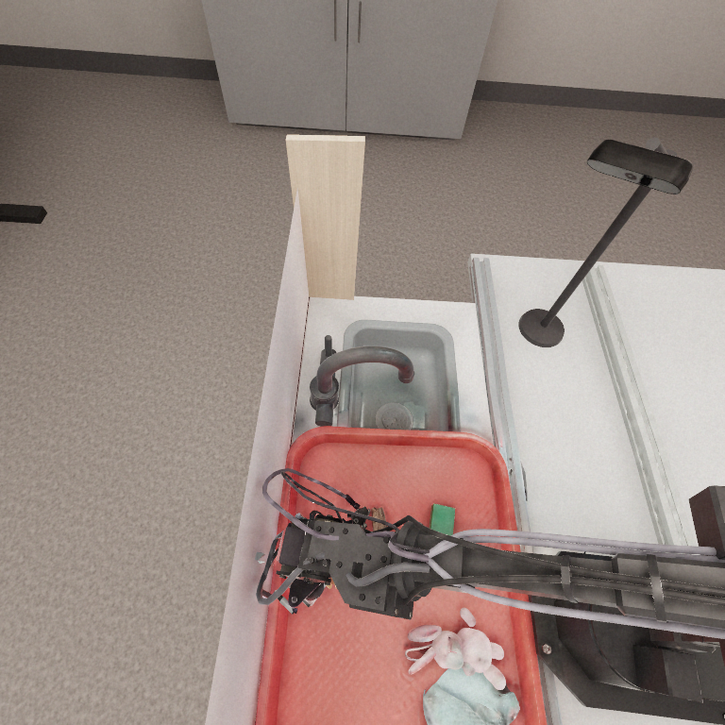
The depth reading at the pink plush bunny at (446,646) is 0.5 m.
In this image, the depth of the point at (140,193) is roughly 1.9 m.
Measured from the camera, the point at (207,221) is 1.8 m away.
